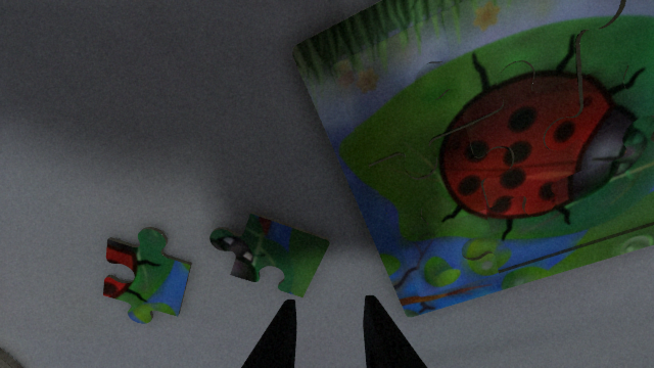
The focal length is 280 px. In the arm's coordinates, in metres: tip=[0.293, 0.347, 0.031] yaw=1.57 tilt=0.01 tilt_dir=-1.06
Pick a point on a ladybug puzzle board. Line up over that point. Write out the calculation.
Ladybug puzzle board: pixel (614, 193)
Going straight down, the gripper lands at: (329, 227)
Offset right in the picture ≈ 0.128 m
Offset up in the picture ≈ 0.020 m
Picture right, in the arm's axes = (cos(yaw), sin(yaw)) = (cos(1.57), sin(1.57)) = (0.001, 1.000)
Picture up, in the arm's axes = (-sin(yaw), cos(yaw)) = (-1.000, 0.001)
Move = offset right × picture right + offset up × picture up = 0.128 × (0.001, 1.000) + 0.020 × (-1.000, 0.001) = (-0.020, 0.128) m
Goal = tip + move = (0.293, 0.347) + (-0.020, 0.128) = (0.273, 0.475) m
Distance to move = √((-0.020)² + 0.128²) = 0.130 m
Lined up before moving (within 0.02 m)? 0.130 ≥ 0.02, so no
